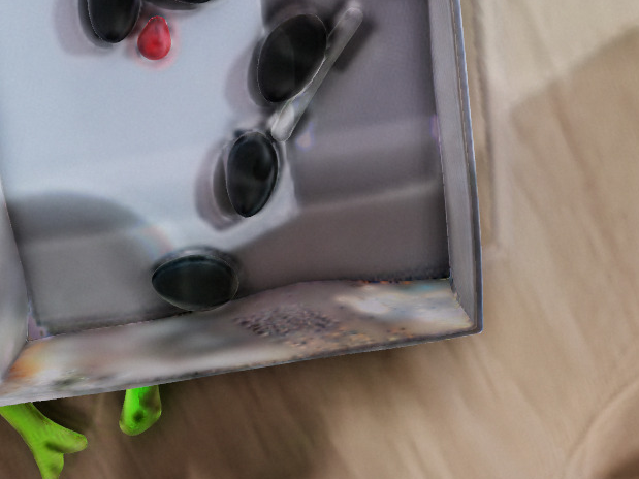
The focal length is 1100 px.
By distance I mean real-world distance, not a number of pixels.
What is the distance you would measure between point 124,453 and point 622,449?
8.3 cm

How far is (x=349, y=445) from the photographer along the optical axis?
7.16 inches

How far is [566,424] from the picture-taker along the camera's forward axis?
0.599ft

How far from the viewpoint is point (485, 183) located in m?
0.172

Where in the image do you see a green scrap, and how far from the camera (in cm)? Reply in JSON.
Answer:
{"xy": [139, 418], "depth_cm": 17.3}

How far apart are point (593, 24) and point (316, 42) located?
0.042m

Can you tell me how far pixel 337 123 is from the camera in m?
0.166

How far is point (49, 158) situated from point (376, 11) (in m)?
0.054

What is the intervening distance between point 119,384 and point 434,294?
50mm

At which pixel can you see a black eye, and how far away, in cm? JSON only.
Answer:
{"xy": [276, 74], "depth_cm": 16.0}

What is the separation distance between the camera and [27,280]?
6.68 inches

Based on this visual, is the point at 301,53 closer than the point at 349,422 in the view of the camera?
Yes

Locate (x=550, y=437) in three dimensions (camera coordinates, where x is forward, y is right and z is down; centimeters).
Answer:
(18.3, 3.8, 3.3)

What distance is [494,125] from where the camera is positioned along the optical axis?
17.0 cm

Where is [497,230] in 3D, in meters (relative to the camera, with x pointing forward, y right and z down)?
(0.174, 0.028, -0.001)

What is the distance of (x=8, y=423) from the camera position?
17.8 cm

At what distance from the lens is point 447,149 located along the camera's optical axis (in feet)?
0.519
